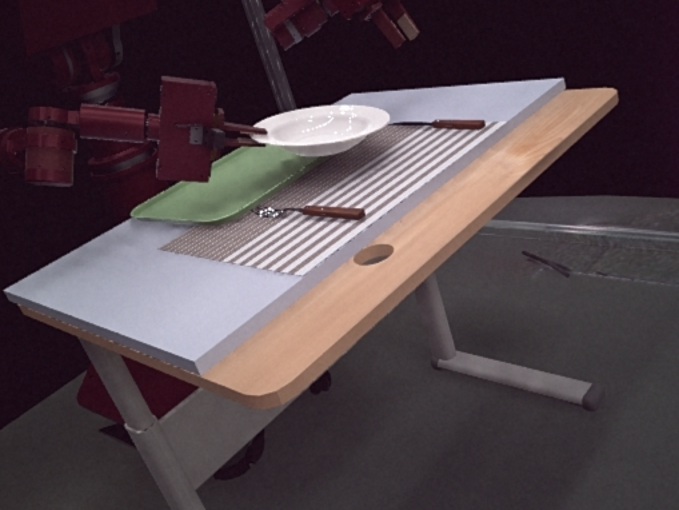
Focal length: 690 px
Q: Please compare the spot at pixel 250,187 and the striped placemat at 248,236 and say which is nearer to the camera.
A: The striped placemat at 248,236
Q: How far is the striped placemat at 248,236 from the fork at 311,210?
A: Roughly 93 millimetres
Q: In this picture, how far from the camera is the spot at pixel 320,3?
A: Roughly 1378 millimetres
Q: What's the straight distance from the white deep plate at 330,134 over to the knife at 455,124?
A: Roughly 200 millimetres
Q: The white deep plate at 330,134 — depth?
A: Roughly 1102 millimetres
